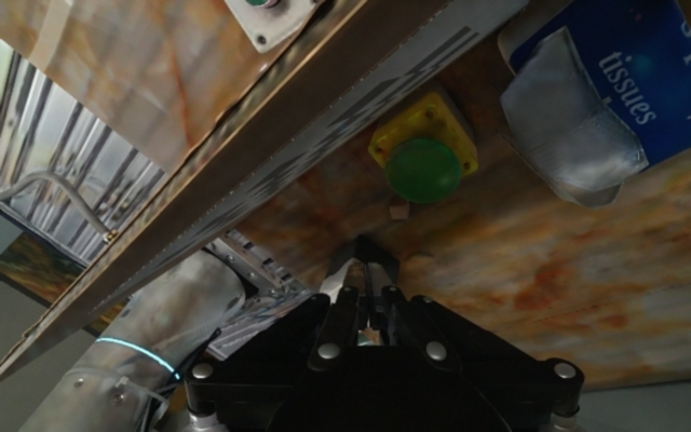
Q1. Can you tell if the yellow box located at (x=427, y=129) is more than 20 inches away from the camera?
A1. No.

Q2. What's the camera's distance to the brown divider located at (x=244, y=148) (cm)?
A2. Estimated at 7.8 centimeters.

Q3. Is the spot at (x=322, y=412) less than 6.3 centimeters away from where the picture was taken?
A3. No.

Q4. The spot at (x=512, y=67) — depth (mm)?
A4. Close to 228 millimeters.

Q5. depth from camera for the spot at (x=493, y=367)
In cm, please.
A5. Looks like 10.3 centimeters.

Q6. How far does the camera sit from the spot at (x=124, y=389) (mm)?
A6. Roughly 391 millimeters from the viewpoint.

